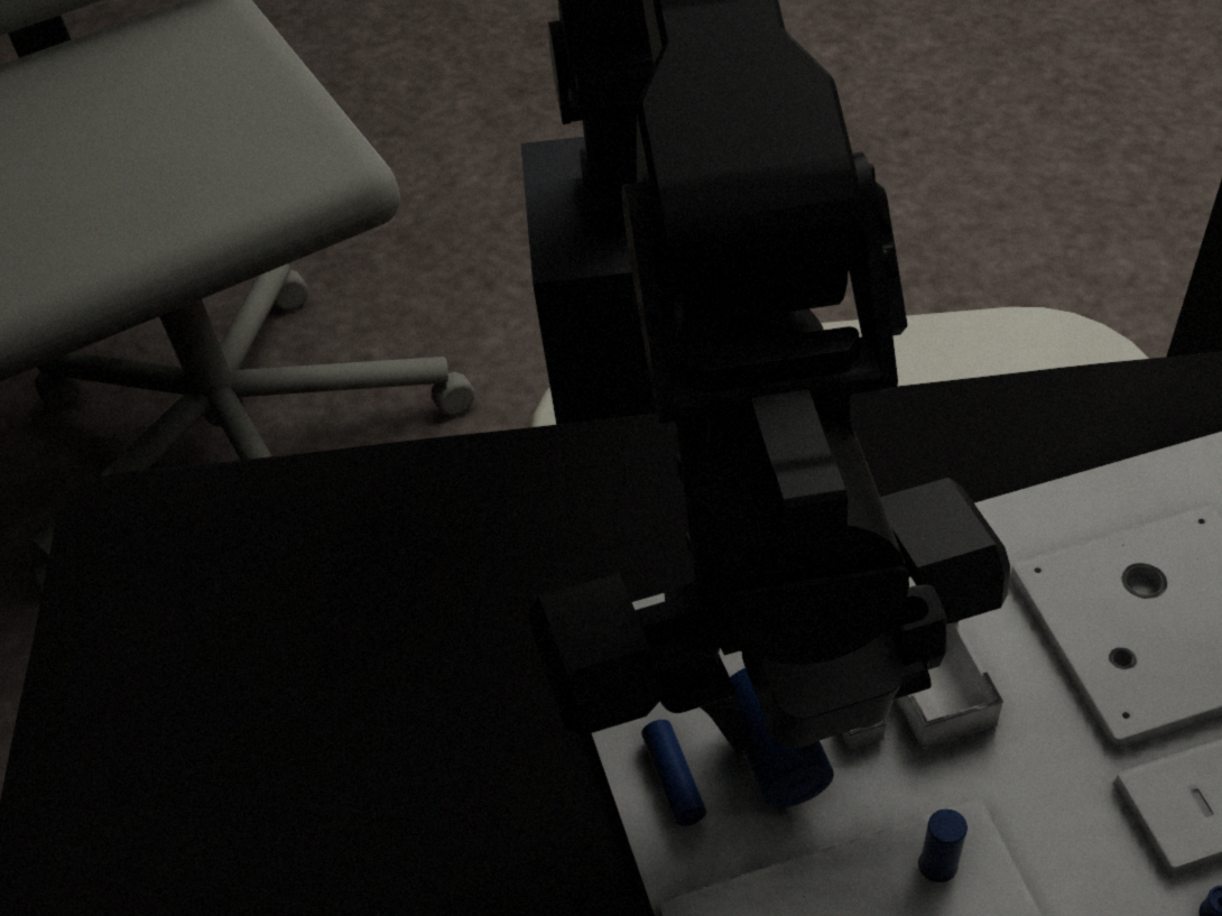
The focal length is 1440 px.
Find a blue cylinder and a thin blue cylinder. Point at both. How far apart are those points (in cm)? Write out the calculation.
Blue cylinder: pixel (940, 863), depth ≈ 59.8 cm
Thin blue cylinder: pixel (691, 803), depth ≈ 63.7 cm
Offset in the image plane ≈ 10.6 cm
Depth offset = 63.7 - 59.8 = 3.9 cm
Straight-line distance = √(offset in the image plane² + depth offset²) = √(10.6² + 3.9²) = 11.3 cm
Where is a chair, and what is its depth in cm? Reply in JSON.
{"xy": [190, 193], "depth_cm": 141.6}
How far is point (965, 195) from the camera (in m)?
2.092
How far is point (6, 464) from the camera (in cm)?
186.5
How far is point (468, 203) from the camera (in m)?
2.130
